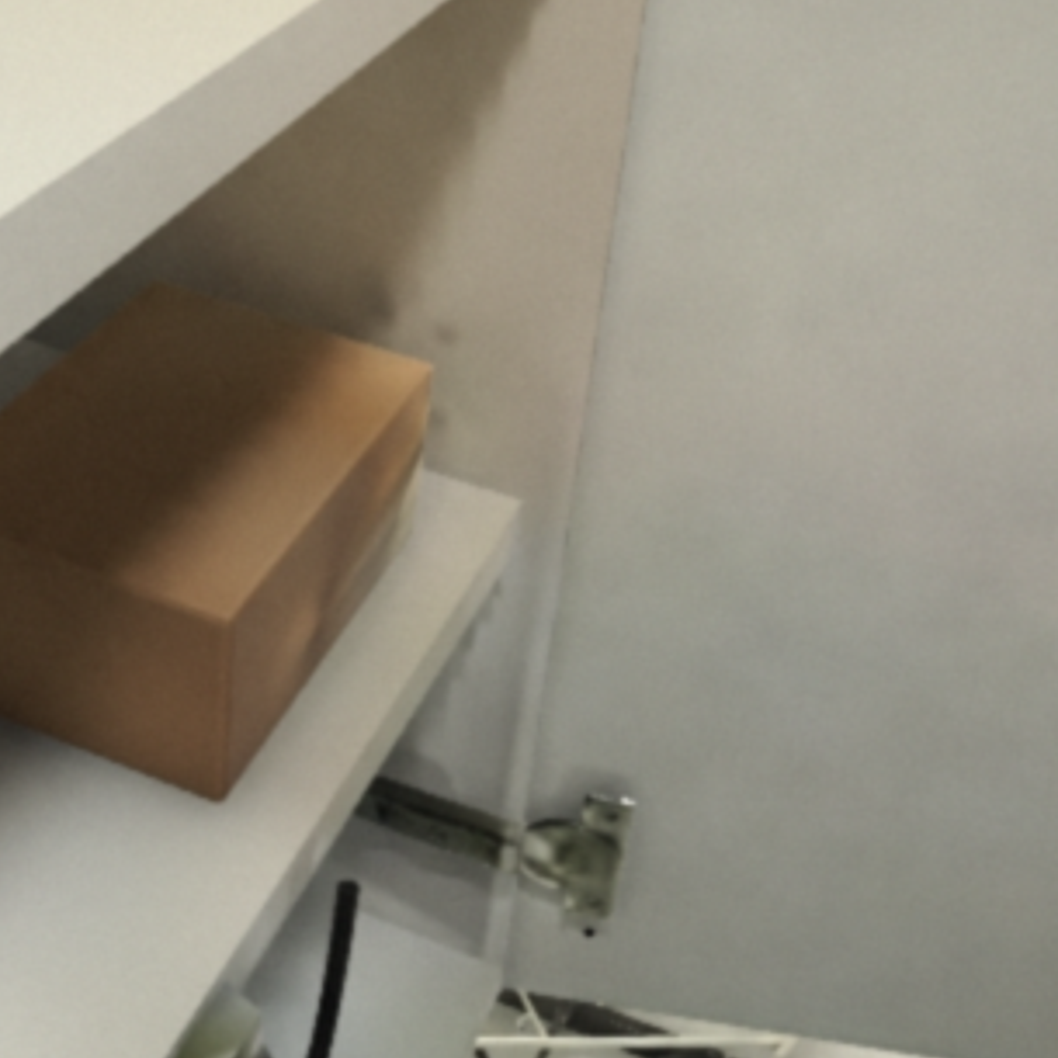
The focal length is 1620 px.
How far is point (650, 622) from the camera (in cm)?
51.4
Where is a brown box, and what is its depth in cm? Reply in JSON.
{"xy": [57, 539], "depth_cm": 36.8}
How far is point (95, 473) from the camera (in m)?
0.388
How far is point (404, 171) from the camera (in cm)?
44.9
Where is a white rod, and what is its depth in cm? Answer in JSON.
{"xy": [733, 1042], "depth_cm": 110.2}
